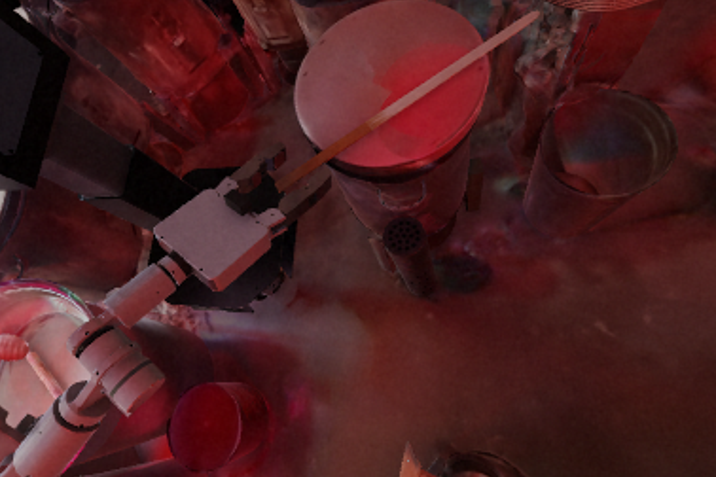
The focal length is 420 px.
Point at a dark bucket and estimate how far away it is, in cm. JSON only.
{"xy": [608, 139], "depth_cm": 124.1}
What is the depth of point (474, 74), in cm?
79.8
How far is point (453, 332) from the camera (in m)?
1.442
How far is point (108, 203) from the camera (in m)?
1.042
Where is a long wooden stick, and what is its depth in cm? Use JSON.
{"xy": [281, 186], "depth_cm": 84.2}
